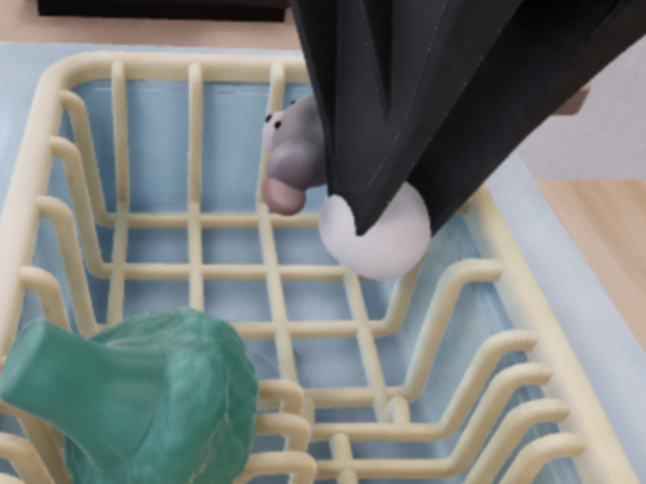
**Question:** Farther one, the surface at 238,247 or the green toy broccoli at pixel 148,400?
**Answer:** The surface at 238,247.

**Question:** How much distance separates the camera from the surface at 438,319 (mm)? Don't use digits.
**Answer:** One hundred eighty-nine millimetres.

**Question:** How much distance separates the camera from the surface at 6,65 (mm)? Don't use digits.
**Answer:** Two hundred twenty-four millimetres.

